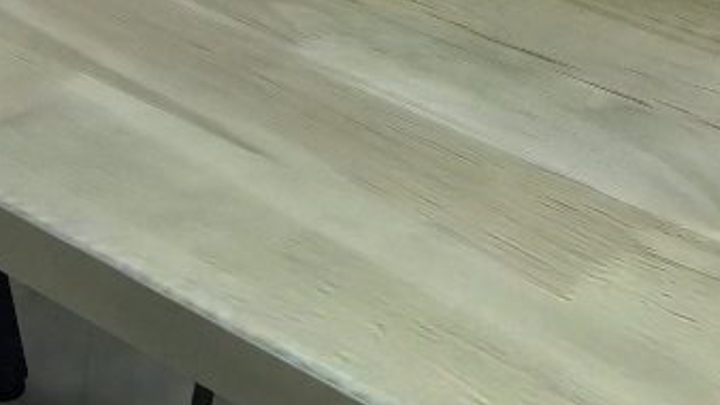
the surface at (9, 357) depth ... 57.9 in
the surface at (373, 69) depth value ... 23.9 in
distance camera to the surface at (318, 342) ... 19.2 in
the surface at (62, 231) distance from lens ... 21.1 in
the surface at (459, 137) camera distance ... 22.4 in
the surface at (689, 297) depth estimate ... 19.5 in
